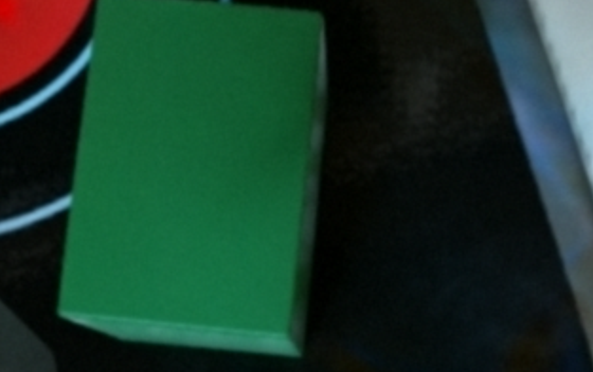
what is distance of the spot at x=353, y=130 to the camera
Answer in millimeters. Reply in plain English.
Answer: The distance between the lens and the spot at x=353, y=130 is 185 millimeters.
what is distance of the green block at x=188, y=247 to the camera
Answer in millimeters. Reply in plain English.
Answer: The distance between the lens and the green block at x=188, y=247 is 143 millimeters.
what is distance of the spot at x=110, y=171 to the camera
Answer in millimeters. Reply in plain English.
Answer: The distance between the lens and the spot at x=110, y=171 is 145 millimeters.
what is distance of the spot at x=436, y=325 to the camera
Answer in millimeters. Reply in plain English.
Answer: The distance between the lens and the spot at x=436, y=325 is 179 millimeters.
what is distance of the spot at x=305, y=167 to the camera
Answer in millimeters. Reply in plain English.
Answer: The distance between the lens and the spot at x=305, y=167 is 144 millimeters.
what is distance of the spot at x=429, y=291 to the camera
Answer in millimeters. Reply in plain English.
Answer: The distance between the lens and the spot at x=429, y=291 is 180 millimeters.
